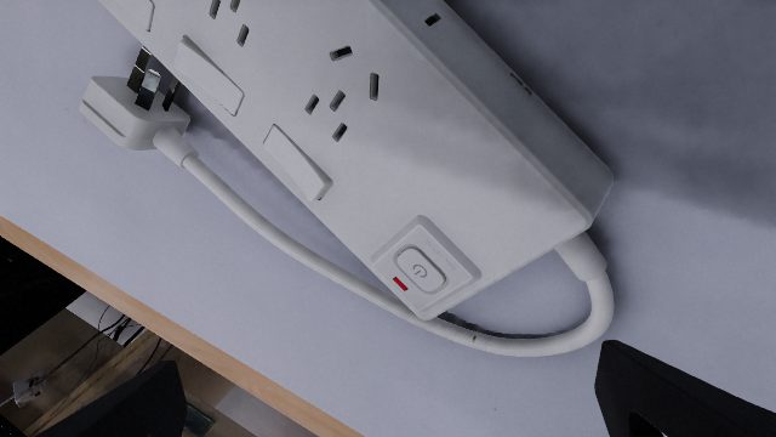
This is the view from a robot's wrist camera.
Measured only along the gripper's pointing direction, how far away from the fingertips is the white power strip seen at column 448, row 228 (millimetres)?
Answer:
about 60 millimeters
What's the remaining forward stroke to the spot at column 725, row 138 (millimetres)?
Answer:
about 39 millimeters
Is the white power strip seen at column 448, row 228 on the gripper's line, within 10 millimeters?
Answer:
no
